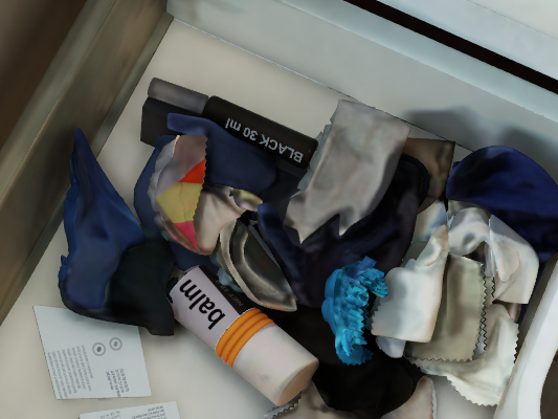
The depth of the flat white printed rectangle located at (92, 350) is ninety-seven centimetres.
From the grey cloth located at (366, 137) to the small off-white packet located at (404, 300) it is nine centimetres.
The straight-line distance between pixel (265, 241) and the flat white printed rectangle located at (92, 350) is eleven centimetres.
The distance from the camera to the white bottle located at (196, 299) is ninety-six centimetres.
Going straight from the white bottle located at (196, 299) to the crumpled dark blue cloth located at (89, 262) covers six centimetres.
The distance from pixel (13, 325) to pixel (517, 127) is twenty-nine centimetres.
Pixel (492, 266) appears at a camera distance of ninety-seven centimetres.
